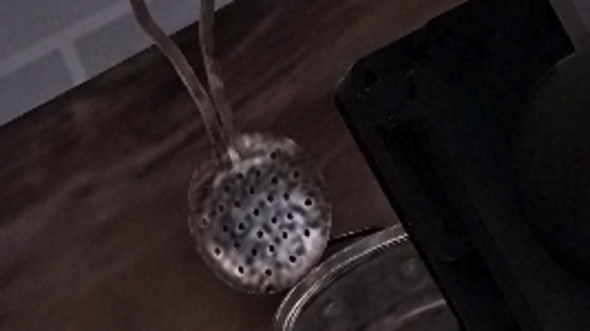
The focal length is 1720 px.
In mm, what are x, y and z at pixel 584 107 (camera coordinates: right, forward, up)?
(58, 343, 12)

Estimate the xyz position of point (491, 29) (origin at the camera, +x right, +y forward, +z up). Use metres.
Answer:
(0.044, 0.383, 0.030)

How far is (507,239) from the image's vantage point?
0.373 m

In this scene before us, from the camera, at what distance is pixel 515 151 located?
375 mm

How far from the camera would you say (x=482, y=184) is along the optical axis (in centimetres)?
37.4

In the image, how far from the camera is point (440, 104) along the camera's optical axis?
14.79 inches

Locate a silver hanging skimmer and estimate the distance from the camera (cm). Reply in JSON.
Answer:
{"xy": [233, 153], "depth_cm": 51.0}

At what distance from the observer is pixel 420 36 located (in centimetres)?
38.7

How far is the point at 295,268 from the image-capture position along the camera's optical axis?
0.516m

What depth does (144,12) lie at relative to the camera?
19.03 inches

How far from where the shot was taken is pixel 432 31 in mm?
385
